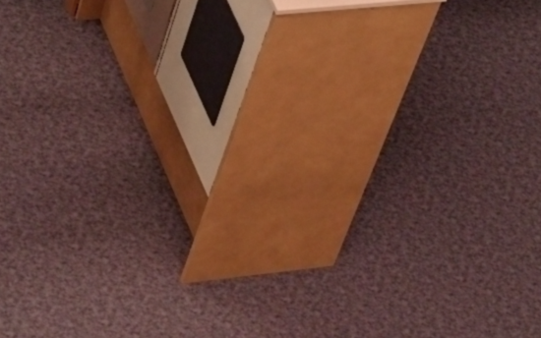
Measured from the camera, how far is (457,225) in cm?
483.7

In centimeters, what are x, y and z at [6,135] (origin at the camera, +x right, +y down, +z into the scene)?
(-44.1, -5.7, 471.5)

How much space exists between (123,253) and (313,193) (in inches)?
13.10

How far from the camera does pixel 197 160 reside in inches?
176.43

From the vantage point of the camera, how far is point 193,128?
448.3 cm

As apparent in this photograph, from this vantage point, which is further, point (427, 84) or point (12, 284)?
point (427, 84)

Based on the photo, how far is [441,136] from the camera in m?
4.977

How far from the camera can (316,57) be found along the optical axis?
4262 millimetres

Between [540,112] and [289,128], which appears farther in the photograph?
[540,112]

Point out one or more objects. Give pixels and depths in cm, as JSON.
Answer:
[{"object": "white door", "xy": [197, 66], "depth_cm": 443.9}]

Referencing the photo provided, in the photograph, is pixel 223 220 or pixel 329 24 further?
pixel 223 220

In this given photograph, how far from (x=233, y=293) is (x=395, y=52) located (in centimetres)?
53.7

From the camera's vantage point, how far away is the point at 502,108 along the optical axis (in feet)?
16.616

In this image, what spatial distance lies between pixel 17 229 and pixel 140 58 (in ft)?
1.347

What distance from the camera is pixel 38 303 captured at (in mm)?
4485

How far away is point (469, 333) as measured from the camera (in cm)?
467.4

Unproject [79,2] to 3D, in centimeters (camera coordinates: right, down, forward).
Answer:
(-33.7, -29.4, 497.7)

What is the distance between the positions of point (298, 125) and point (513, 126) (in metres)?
0.772
